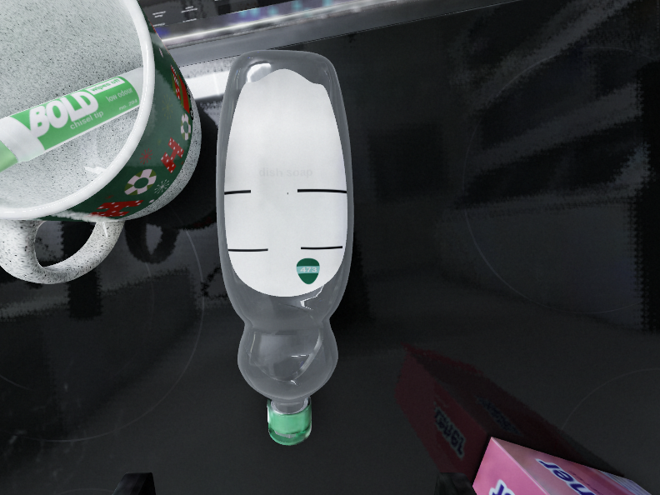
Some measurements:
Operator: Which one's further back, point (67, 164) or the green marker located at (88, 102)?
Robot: The more distant is point (67, 164).
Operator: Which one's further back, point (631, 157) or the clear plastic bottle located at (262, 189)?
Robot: The more distant is point (631, 157).
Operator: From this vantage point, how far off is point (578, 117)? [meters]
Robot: It's about 0.227 meters away.
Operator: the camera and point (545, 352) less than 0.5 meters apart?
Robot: yes
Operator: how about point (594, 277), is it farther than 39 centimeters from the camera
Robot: no
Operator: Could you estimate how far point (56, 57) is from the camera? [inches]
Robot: Close to 5.1 inches.
